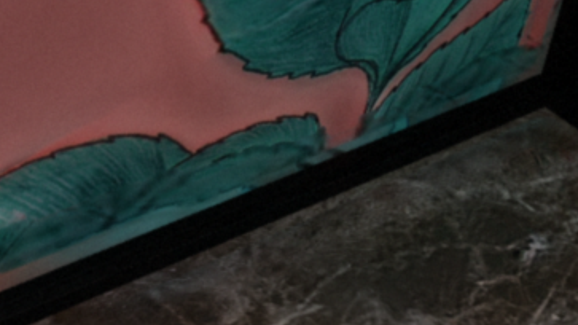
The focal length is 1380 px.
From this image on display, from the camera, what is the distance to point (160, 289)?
0.718 metres

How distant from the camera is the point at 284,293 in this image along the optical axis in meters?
0.726

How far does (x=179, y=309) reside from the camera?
0.707m

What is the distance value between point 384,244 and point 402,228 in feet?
0.062

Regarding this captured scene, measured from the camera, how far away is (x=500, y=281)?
2.481 ft

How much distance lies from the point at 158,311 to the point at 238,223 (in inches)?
3.91

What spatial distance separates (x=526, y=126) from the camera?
2.878 feet

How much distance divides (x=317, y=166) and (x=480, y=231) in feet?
0.362

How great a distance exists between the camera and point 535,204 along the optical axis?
814 millimetres

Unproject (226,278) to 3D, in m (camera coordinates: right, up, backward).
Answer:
(-0.033, -0.061, -0.731)

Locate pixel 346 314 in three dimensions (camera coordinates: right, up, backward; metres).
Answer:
(0.030, -0.079, -0.720)

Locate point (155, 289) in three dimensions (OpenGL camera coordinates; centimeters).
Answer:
(-7.0, -6.6, -71.7)

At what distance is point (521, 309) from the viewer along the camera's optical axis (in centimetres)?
74.0

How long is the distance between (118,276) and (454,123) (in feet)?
0.890

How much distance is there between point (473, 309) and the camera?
2.411 ft

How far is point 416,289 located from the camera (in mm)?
742
